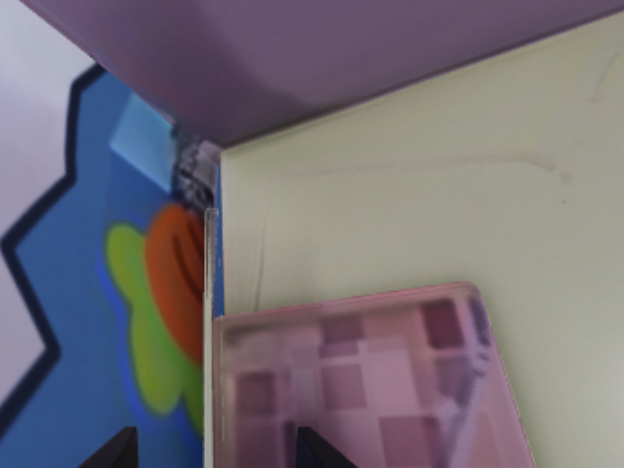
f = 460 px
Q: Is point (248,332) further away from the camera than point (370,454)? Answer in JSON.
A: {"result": true}
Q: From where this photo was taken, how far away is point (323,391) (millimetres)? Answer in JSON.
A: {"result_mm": 187}
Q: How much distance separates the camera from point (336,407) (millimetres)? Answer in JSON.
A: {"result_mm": 184}
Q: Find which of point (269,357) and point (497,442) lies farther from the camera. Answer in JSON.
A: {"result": "point (269,357)"}
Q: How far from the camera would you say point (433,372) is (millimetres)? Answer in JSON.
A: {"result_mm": 179}
